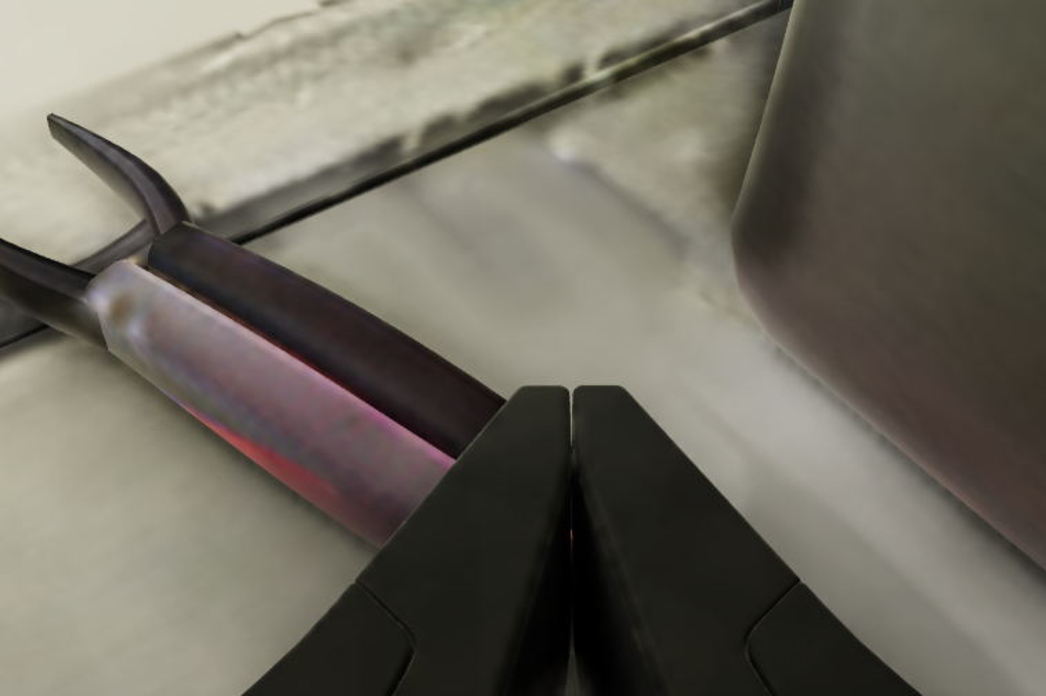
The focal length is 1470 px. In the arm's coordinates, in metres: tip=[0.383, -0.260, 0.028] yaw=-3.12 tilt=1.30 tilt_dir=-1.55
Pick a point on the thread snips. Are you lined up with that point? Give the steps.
Thread snips: pixel (238, 321)
Going straight down, the gripper lands at: (566, 494)
Error right in the image ≈ -0.032 m
Error up in the image ≈ 0.024 m
Image right, in the arm's axes = (cos(yaw), sin(yaw)) = (cos(-3.12), sin(-3.12)) = (-1.000, -0.022)
Image up, in the arm's axes = (-sin(yaw), cos(yaw)) = (0.022, -1.000)
Move = error right × image right + error up × image up = -0.032 × (-1.000, -0.022) + 0.024 × (0.022, -1.000) = (0.033, -0.023) m
Target = tip + move = (0.383, -0.260) + (0.033, -0.023) = (0.416, -0.283) m
Length of the move = √(0.033² + (-0.023)²) = 0.040 m
Lined up (within 0.02 m)? 0.040 ≥ 0.02, so no
